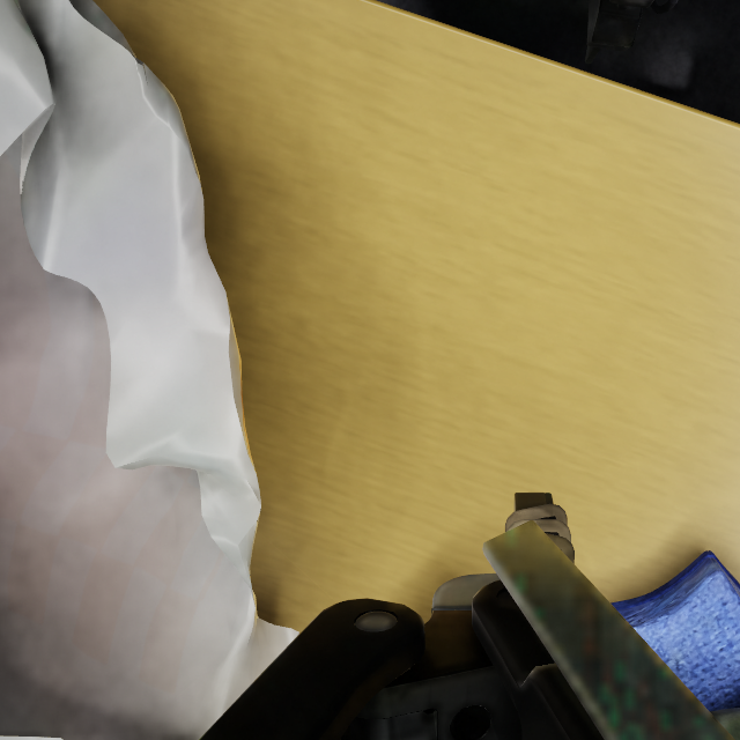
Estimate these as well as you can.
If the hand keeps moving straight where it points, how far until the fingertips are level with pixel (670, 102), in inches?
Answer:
8.9 inches forward.
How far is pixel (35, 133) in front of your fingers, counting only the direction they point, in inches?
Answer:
It's 5.8 inches.
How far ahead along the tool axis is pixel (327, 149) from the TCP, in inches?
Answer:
Approx. 9.0 inches.
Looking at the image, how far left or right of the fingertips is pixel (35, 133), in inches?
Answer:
7.0 inches left to line up with pixel (35, 133).
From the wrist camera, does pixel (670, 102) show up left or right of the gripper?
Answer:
I'd say right.
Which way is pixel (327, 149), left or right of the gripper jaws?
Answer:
I'd say left.
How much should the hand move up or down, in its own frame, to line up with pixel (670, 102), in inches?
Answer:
Move 3.4 inches up.
